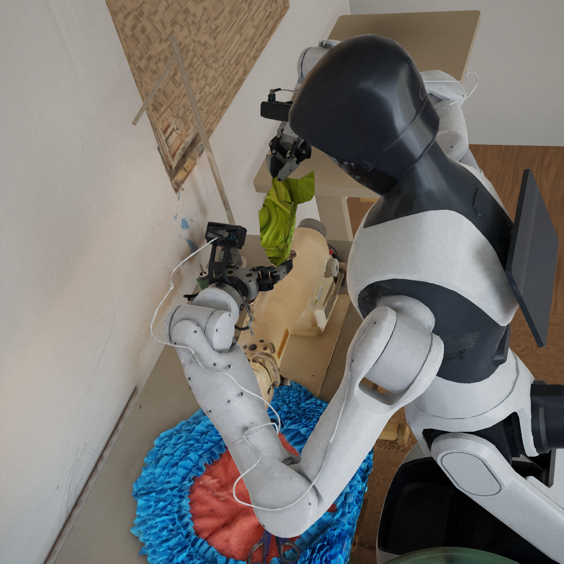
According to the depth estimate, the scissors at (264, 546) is 1.53 meters from the camera.
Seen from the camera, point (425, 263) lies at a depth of 1.22 meters.
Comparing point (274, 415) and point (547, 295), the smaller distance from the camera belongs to point (547, 295).
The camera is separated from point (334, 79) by 1.14 meters.
